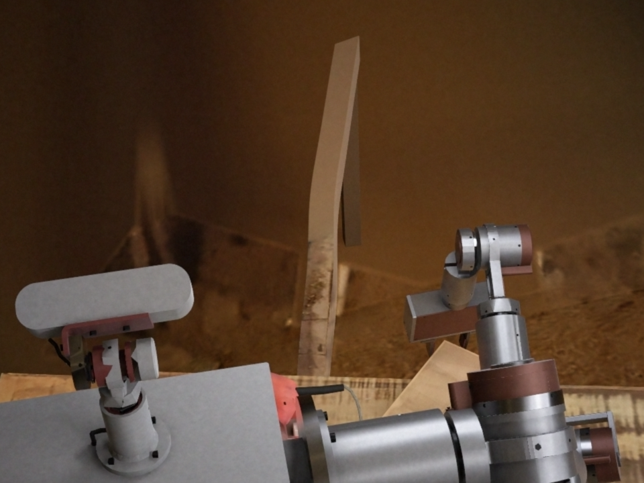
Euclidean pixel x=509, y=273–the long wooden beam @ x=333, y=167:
31.0 inches.
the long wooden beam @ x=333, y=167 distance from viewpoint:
92.8 inches.
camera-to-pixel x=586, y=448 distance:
58.4 inches.
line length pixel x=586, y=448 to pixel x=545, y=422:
15.4 inches.
